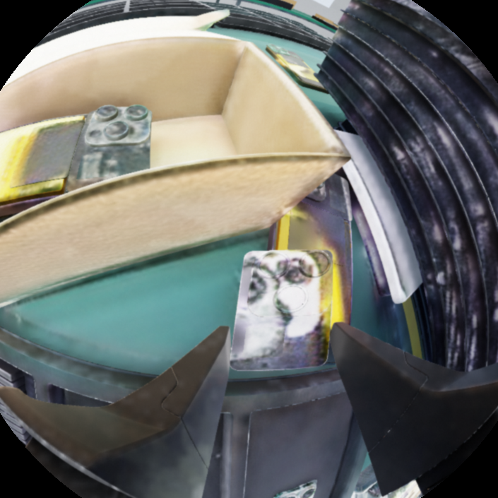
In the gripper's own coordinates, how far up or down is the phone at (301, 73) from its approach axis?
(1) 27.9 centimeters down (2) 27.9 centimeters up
2
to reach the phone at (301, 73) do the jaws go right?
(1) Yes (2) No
1
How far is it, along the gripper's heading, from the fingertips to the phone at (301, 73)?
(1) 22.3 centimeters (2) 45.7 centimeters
1
